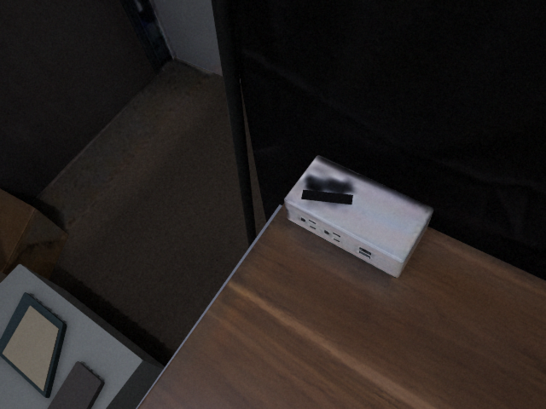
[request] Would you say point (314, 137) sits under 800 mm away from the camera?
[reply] yes
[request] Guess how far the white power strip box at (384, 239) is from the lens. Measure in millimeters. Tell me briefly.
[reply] Around 445 mm.
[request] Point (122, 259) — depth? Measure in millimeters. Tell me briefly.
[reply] Around 1516 mm.
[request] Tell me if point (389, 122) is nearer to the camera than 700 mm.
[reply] yes
